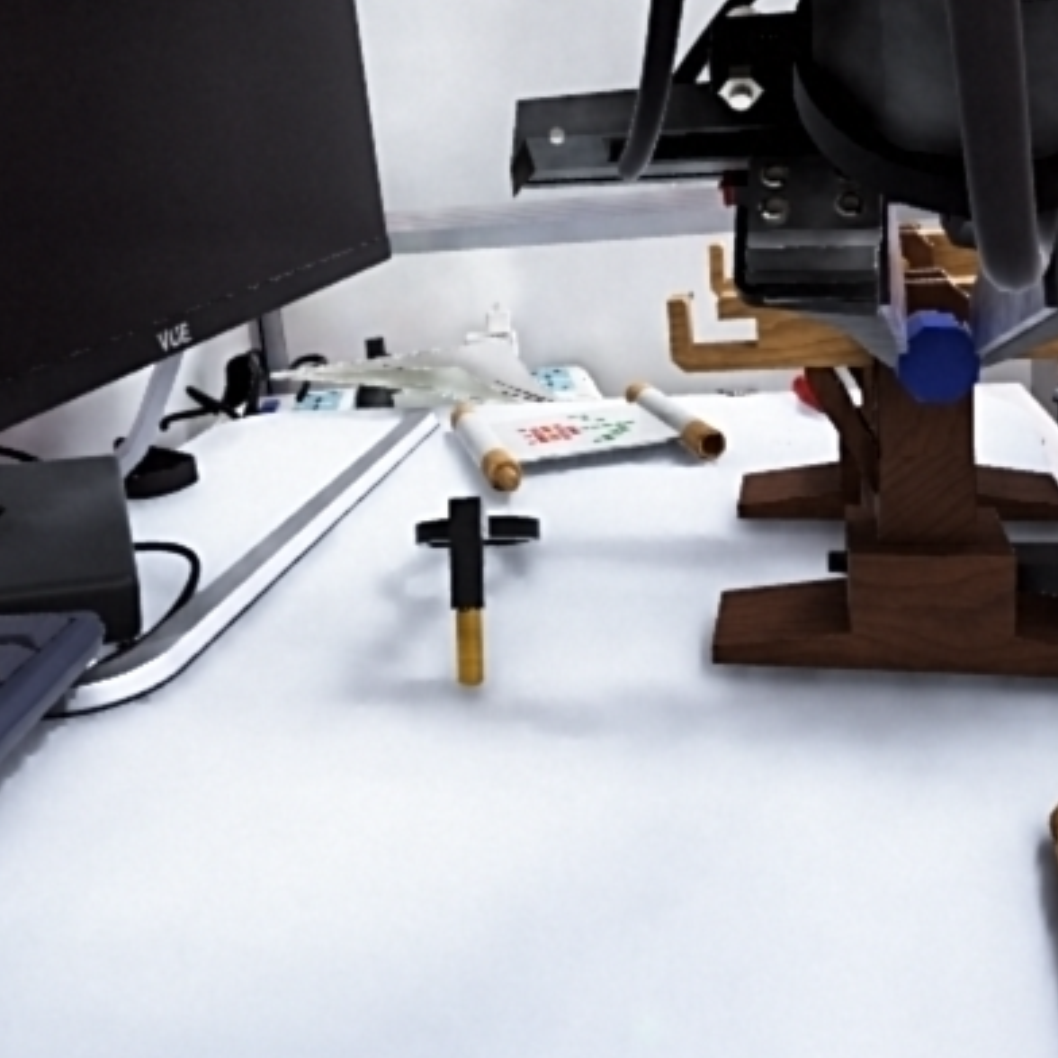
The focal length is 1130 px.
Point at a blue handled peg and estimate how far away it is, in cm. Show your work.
Position in the image: (940, 376)
Opposite edges: (936, 313), (936, 401)
Span in the image = 401 - 313 = 88 px
True span ≈ 2.2 cm
Depth = focal length * true span / span in the image = 1130 * 2.2 / 88 = 28.2 cm
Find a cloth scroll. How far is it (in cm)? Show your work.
Position in the image: (492, 454)
Opposite edges: (468, 450), (703, 420)
Span in the image = sqrt((703 - 468)^2 + (450 - 420)^2) = 237 px
True span ≈ 11.4 cm
Depth = focal length * true span / span in the image = 1130 * 11.4 / 237 = 54.4 cm
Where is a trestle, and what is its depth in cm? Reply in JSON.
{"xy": [886, 624], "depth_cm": 32.1}
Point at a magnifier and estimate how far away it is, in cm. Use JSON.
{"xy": [465, 543], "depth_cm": 34.1}
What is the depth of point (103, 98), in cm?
42.8
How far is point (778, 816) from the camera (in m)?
0.267
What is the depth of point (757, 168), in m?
0.208
